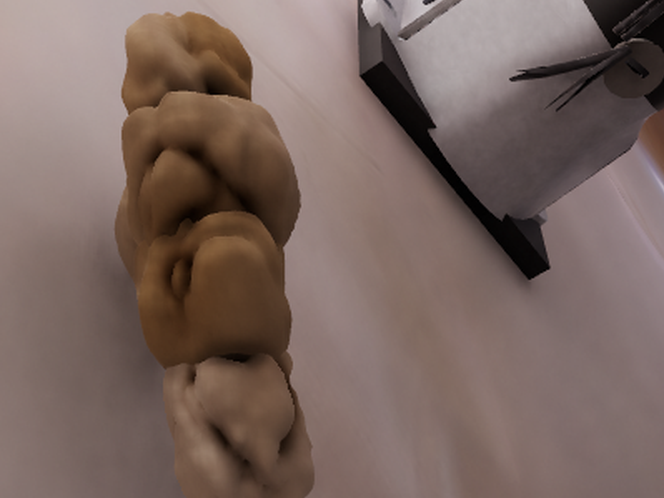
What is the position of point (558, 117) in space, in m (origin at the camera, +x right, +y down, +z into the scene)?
(0.122, -0.071, 0.604)

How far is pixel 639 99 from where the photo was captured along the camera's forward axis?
604 mm

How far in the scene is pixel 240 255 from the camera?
0.23 meters

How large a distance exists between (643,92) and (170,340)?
418mm

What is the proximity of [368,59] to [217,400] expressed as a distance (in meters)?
0.39

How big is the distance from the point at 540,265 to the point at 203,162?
43.7 cm

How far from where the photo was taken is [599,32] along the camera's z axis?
23.01 inches

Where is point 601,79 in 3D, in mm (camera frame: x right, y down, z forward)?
(143, -90, 593)

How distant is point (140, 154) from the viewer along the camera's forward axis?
10.10 inches

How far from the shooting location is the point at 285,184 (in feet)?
0.84

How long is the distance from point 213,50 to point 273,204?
44 mm

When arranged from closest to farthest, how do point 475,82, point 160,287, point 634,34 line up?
point 160,287
point 634,34
point 475,82

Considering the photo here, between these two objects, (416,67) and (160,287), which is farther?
(416,67)

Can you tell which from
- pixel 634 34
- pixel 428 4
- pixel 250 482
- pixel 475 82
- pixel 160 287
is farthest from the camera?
pixel 428 4

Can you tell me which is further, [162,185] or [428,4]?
[428,4]

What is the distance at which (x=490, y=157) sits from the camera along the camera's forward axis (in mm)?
611

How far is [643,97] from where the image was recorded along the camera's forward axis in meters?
0.60

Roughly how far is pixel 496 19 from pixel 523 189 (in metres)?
0.10

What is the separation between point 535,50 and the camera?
594 millimetres

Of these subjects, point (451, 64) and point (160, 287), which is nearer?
point (160, 287)

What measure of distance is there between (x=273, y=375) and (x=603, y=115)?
16.39 inches

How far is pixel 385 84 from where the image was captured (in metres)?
0.59

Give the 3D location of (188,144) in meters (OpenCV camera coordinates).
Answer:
(-0.032, -0.023, 0.252)
